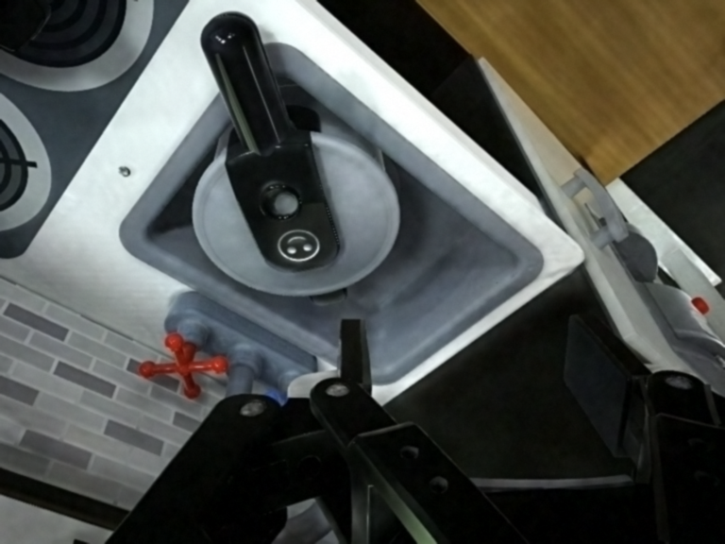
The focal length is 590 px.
What depth would a depth sensor at the camera report for the red cross faucet handle seen at (185,365)? Tell me briefly. Answer: Its depth is about 0.396 metres.
How much farther away does point (627,405) sit than point (486,542)? Tell me briefly. Answer: My estimate is 0.058 metres.
Find the distance between point (469,539) and the camera. Tell me briefly. Answer: Approximately 0.075 metres.
Need depth of point (601,252) from the camera. Tell me briefly. Answer: I'd say 0.485 metres.
Camera distance of point (206,272)? Tell me briefly. Answer: Around 0.423 metres.
Distance of point (365,269) from the lens? Tell me briefly. Answer: Around 0.404 metres.
